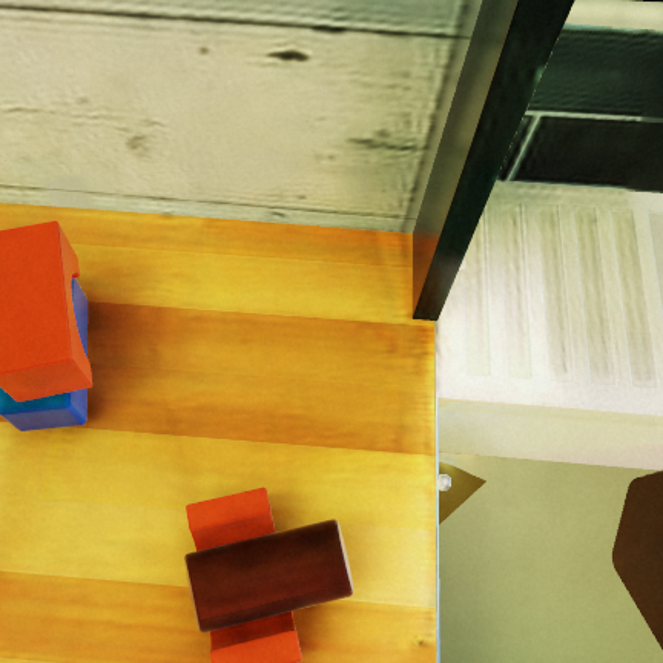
Question: Please estimate the fingertips' distance from the red block at (25, 263).
Answer: ~21.4 cm

Question: For a student exercise: find the displacement, in the gripper frame, from the fingertips to the brown cylinder at (295, 560).
Answer: right 0.3 cm, down 12.0 cm and forward 12.3 cm

Question: How much approach distance remains between the fingertips and the blue block at (23, 419)?
Answer: ~17.8 cm

Question: quick check: the blue block at (23, 419) left or right of the tool tip
Answer: left

Question: Determine the axial distance between the fingertips and pixel (324, 318).
Answer: ~23.0 cm

Question: Is pixel (324, 318) sitting left or right of the fingertips?
Answer: right

